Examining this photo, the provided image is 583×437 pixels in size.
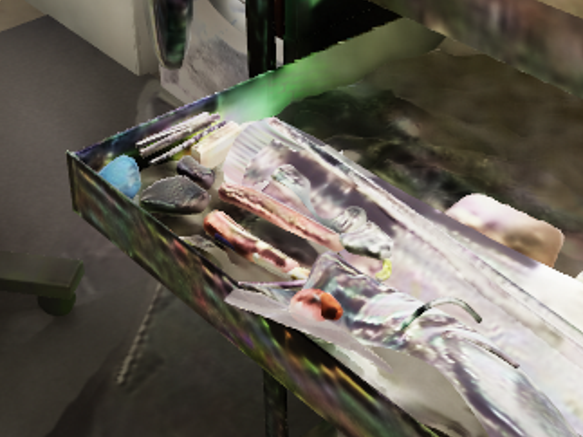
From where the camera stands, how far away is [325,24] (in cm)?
98.6

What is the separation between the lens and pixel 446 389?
2.244 ft

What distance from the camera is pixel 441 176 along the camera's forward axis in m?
0.87

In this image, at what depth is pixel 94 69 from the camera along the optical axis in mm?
2430

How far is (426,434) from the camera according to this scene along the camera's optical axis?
1.997 feet

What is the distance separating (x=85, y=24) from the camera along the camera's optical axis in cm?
250.8

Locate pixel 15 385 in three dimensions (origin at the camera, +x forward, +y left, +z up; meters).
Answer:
(1.673, 0.415, -0.250)

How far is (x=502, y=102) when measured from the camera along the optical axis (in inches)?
37.82

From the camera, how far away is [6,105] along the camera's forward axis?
2.31 meters

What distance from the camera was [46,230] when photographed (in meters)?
1.98

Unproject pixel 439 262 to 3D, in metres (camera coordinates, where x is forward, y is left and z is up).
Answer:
(0.688, -0.091, -0.027)
